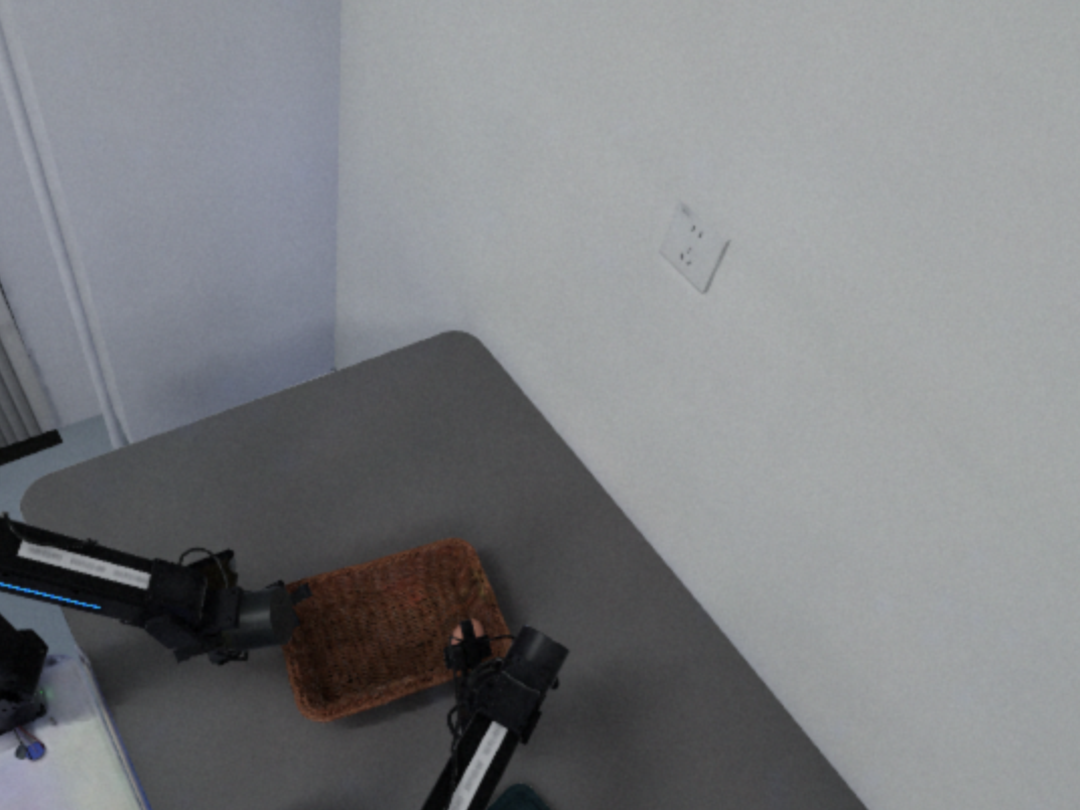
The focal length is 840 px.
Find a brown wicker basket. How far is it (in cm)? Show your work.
Position in the image: (309, 688)
Endpoints: (285, 660), (493, 591)
Size in pixels = √((493 - 285)² + (660 - 591)²) = 219 px
Real size ≈ 28.9 cm
Distance = focal length · real size / size in pixels = 840 · 28.9 / 219 = 110.8 cm
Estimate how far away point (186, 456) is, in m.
1.31
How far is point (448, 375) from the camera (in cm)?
150.5
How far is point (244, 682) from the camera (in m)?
1.11
